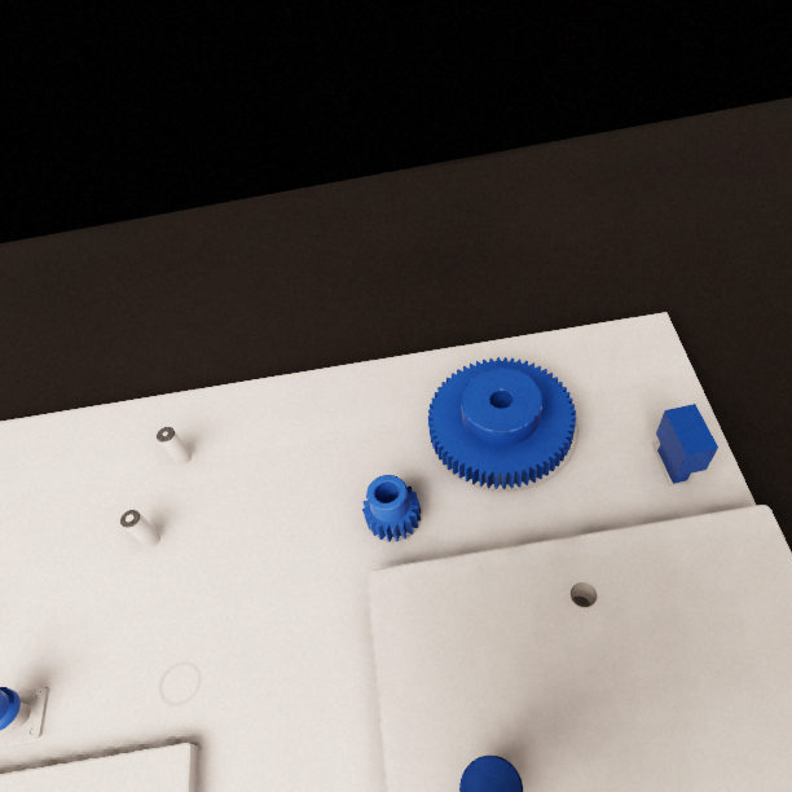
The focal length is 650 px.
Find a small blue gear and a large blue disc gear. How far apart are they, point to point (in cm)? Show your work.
Small blue gear: pixel (386, 506), depth ≈ 24.1 cm
Large blue disc gear: pixel (520, 416), depth ≈ 25.8 cm
Difference in the image plane ≈ 6.3 cm
Depth difference = 25.8 − 24.1 = 1.7 cm
Total distance = √(difference in the image plane² + depth difference²) = √(6.3² + 1.7²) = 6.5 cm
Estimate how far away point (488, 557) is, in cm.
23.5
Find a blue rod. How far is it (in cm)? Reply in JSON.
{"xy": [493, 787], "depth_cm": 16.4}
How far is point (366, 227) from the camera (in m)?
0.368
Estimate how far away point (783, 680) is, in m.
0.206
